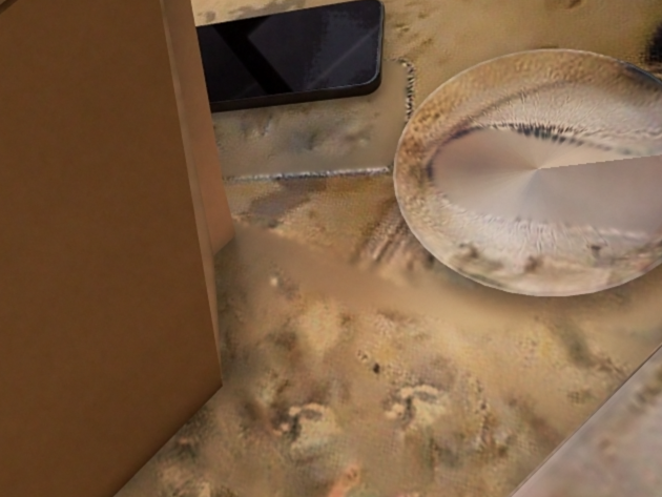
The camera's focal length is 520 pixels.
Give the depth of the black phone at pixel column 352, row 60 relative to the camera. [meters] 0.324 m from the camera.
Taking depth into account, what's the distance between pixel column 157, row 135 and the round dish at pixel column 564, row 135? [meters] Roughly 0.206 m in a straight line.
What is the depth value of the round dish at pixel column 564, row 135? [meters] Around 0.268 m.
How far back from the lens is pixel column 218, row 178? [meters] It's roughly 0.241 m from the lens.
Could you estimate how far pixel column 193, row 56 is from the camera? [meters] The camera is 0.176 m from pixel column 193, row 56.
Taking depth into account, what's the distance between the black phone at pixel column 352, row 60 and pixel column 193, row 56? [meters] Estimated: 0.167 m.
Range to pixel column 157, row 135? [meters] Depth: 0.158 m.
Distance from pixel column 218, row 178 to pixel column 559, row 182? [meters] Estimated: 0.165 m.
